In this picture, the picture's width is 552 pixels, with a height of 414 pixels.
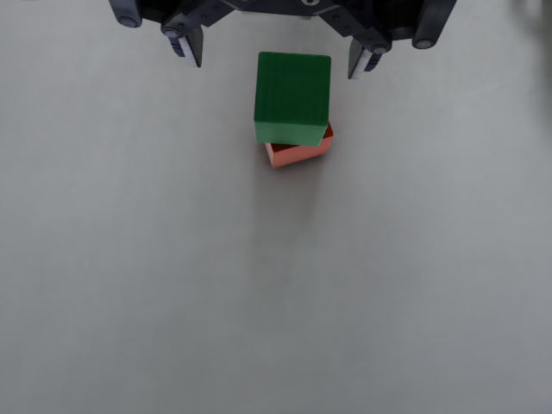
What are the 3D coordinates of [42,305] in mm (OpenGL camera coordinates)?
(-195, -83, -361)

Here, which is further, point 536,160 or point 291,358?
point 536,160

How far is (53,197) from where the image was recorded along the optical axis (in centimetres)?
37.4

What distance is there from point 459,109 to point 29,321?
16.37 inches

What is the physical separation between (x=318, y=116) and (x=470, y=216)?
184 mm

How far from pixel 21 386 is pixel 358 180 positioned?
0.329 metres

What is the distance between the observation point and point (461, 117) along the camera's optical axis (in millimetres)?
391

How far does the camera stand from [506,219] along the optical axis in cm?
37.8

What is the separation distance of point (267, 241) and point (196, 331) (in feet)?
0.314

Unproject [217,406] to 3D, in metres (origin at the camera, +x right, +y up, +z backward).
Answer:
(-0.048, -0.163, -0.352)

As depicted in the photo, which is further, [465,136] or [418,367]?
[465,136]

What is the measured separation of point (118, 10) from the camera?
19.0cm

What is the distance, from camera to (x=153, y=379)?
1.163 feet

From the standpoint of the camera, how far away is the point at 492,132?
38.9 cm

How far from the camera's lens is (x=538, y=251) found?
0.375 metres

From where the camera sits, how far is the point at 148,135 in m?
0.384

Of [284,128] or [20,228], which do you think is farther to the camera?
[20,228]
